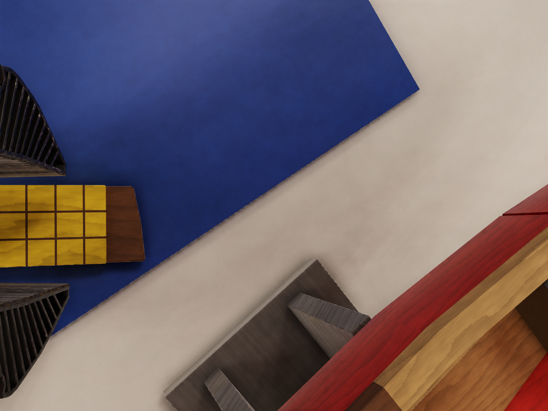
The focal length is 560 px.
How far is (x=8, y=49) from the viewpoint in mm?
215

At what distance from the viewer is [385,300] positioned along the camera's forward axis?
26.1 centimetres

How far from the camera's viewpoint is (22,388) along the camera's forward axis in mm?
215

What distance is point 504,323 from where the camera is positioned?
204 millimetres

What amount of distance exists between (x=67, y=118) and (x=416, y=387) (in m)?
0.164

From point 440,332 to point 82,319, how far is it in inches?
5.72

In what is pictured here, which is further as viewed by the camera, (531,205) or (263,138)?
(263,138)

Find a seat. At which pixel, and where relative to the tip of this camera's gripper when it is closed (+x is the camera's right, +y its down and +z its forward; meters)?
[89,236], offset (0.014, 0.004, 0.019)

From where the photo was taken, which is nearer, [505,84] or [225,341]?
[225,341]

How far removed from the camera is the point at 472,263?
164 mm

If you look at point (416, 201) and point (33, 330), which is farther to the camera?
point (416, 201)

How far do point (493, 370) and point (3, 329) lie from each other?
0.163 m

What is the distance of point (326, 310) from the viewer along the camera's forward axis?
0.664 ft

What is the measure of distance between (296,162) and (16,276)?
122mm

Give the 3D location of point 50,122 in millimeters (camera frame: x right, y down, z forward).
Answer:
(-87, -32, 218)

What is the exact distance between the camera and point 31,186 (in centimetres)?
20.6

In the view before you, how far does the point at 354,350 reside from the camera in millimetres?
161

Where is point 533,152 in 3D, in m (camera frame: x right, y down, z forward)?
(0.134, -0.028, 0.288)
